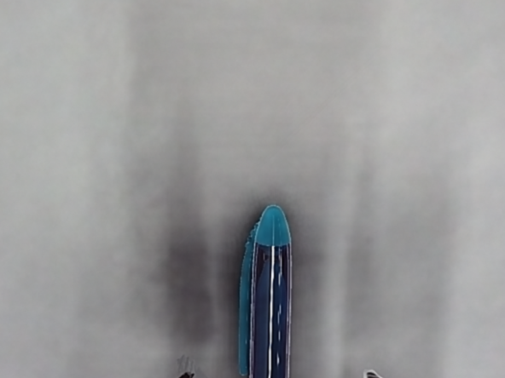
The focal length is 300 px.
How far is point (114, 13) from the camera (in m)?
0.091
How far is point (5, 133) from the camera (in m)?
0.093
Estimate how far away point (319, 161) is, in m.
0.095
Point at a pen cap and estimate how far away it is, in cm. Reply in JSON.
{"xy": [268, 275], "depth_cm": 8.4}
